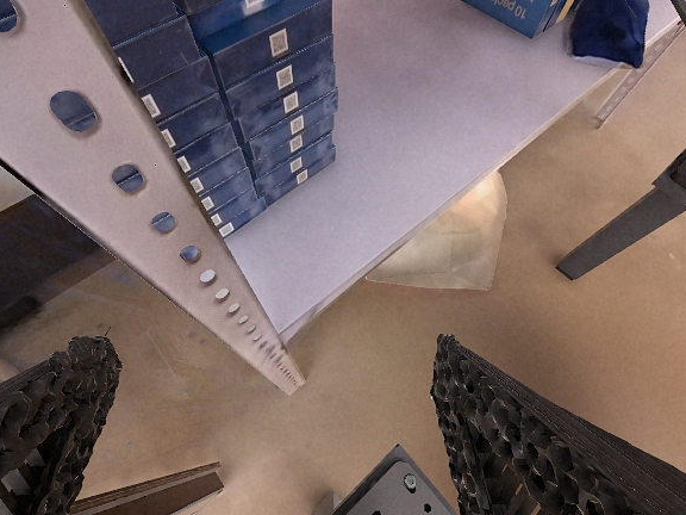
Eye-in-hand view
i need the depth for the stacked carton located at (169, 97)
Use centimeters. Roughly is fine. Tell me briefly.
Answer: About 22 cm.
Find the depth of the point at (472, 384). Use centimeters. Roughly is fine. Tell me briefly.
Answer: About 8 cm.
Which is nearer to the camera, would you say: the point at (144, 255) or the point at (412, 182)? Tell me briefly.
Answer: The point at (144, 255) sits closer.
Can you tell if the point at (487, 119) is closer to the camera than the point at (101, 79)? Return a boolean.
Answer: False
